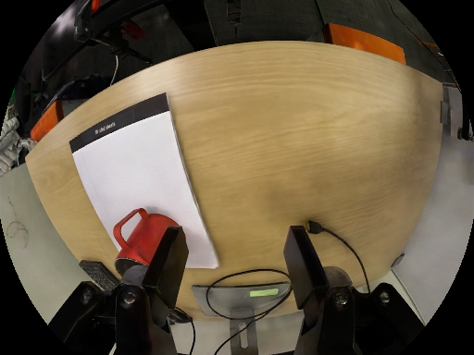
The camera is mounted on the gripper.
| the spot at x=127, y=27 left or right of hand | left |
| up-down alignment to the spot at x=156, y=95, tool frame (centimeters; positive means up) | 8.5 |
| the spot at x=156, y=95 lateral offset from the jaws (centimeters; positive means right) | -9.6 |
| distance from fingertips to the spot at x=239, y=275 (centimeters) | 28.7 |
| TCP to the spot at x=127, y=27 along tool axis (centimeters) | 22.7 |
| tool-frame up/down offset to the spot at x=127, y=27 (centimeters; count up as positive) | 26.7 |
